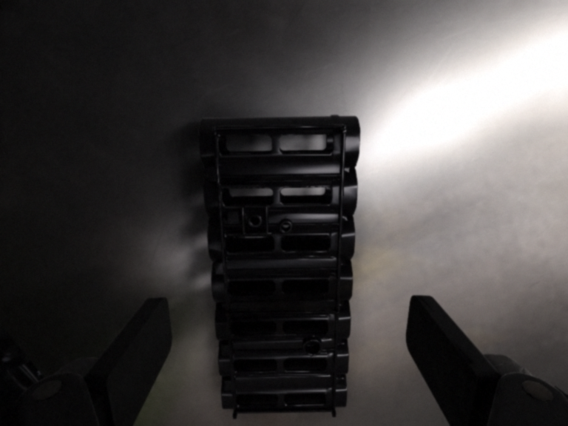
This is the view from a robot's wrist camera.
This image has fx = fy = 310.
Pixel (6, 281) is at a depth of 16.1 centimeters.
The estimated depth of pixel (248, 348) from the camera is 14.8 centimeters.
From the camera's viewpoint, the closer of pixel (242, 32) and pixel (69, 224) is pixel (242, 32).
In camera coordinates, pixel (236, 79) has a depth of 13.5 centimeters.
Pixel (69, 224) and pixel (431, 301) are 16.6 centimeters apart.
